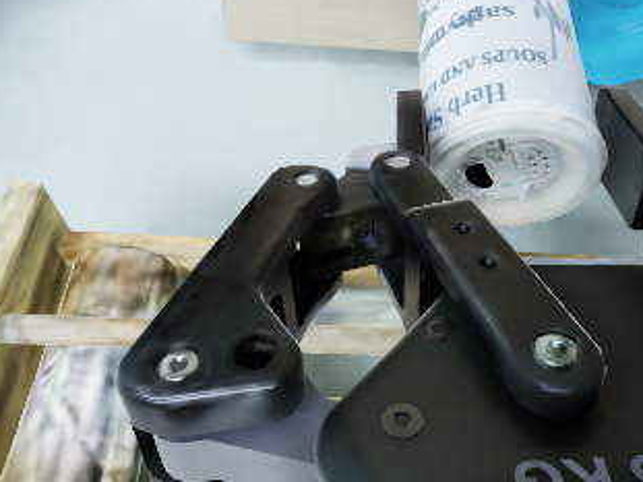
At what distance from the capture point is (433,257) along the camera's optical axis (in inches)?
3.69

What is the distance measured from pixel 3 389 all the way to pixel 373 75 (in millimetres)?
299

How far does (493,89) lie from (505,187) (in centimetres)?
3.3

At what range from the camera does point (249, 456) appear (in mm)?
82

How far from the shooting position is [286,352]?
82 mm

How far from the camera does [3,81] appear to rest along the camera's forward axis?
41.7 centimetres

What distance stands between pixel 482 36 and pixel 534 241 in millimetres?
224

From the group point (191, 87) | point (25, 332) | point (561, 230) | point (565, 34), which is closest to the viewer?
point (565, 34)

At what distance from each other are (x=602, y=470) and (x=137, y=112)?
386 mm

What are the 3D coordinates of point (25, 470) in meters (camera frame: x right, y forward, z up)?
(-0.090, 0.202, -0.070)

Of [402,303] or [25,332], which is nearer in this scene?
[402,303]

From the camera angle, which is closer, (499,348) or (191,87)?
(499,348)

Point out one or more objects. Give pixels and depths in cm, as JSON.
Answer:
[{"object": "white shaker", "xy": [501, 11], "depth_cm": 15.3}]

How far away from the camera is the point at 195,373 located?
8.1cm

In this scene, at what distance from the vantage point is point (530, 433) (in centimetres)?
7.2

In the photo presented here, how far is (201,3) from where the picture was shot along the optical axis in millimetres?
461

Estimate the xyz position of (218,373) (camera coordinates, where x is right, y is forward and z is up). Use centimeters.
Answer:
(-1.3, 8.1, -1.7)

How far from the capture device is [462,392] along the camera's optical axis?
0.078m
